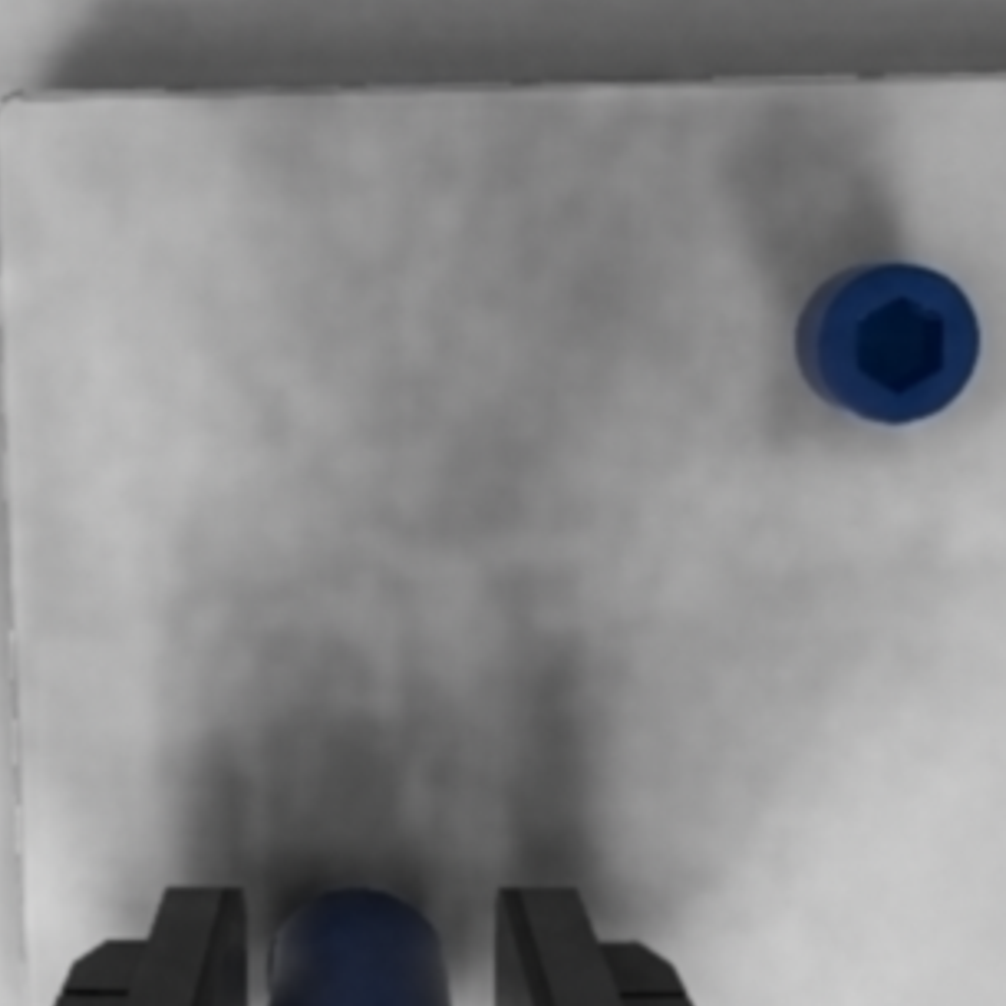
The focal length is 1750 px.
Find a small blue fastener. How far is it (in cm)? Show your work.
Pixel: (915, 341)
Endpoints: (794, 344), (978, 344)
Apparent size = 978 - 794 = 184 px
Real size: about 1.4 cm
Distance from the camera = focal length * real size / apparent size = 1750 * 1.4 / 184 = 13.3 cm
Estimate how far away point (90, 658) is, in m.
0.160
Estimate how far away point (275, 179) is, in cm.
15.3
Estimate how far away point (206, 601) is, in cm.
15.9
